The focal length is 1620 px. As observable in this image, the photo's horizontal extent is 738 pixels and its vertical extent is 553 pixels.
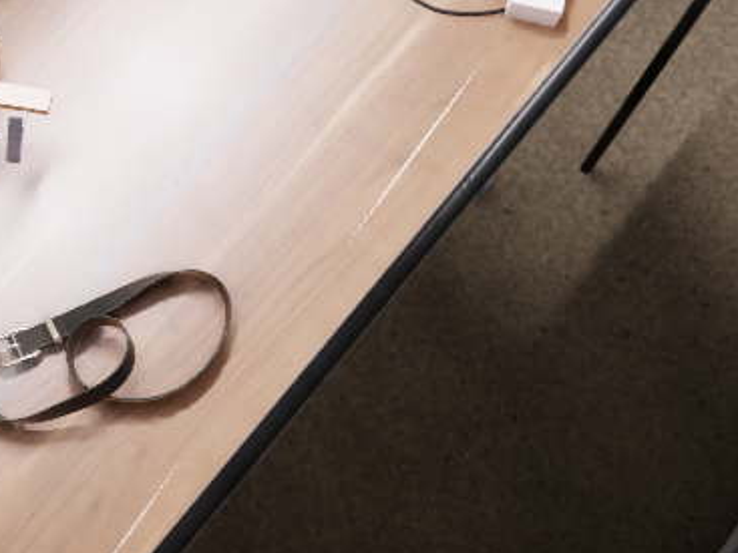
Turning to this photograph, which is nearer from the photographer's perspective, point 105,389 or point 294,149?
point 105,389

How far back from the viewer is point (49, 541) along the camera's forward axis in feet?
5.863

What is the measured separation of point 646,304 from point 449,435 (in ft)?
1.428

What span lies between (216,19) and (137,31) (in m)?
0.098

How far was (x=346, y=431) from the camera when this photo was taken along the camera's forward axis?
9.025 ft

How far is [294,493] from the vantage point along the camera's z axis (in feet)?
8.878

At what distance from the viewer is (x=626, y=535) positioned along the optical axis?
2766 mm

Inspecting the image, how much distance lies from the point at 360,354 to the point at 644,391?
50.3cm

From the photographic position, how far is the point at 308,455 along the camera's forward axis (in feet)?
8.953

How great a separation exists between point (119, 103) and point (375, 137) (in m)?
0.313

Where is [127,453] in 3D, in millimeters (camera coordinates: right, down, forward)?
(-276, 202, 1829)

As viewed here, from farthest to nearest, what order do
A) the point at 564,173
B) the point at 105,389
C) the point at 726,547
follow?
the point at 564,173
the point at 726,547
the point at 105,389

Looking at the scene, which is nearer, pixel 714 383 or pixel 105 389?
pixel 105 389

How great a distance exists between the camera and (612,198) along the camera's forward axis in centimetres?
294.8

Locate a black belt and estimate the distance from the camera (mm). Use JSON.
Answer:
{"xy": [29, 342], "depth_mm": 1841}

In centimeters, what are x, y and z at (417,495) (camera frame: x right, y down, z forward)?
(8.2, 37.2, 273.5)

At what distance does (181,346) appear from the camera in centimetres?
187.5

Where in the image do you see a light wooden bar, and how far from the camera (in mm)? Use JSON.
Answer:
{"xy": [25, 99], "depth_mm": 1822}

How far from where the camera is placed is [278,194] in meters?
1.948
